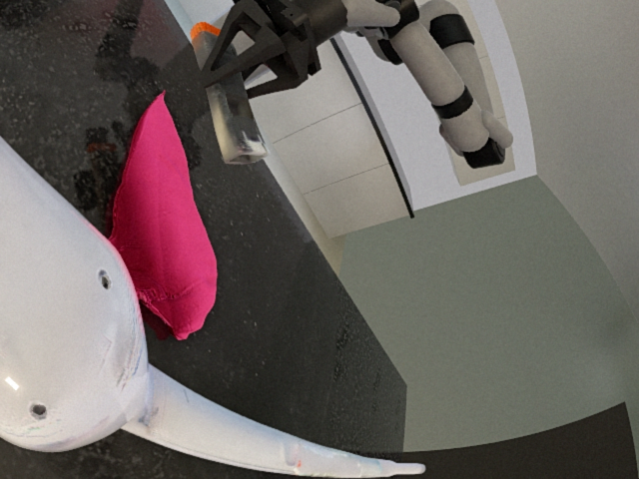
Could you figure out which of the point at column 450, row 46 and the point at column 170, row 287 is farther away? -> the point at column 450, row 46
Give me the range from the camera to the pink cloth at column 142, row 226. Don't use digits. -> two hundred fifty-five millimetres
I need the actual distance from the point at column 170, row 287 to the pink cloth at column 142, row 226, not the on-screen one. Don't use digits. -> seventy-one millimetres
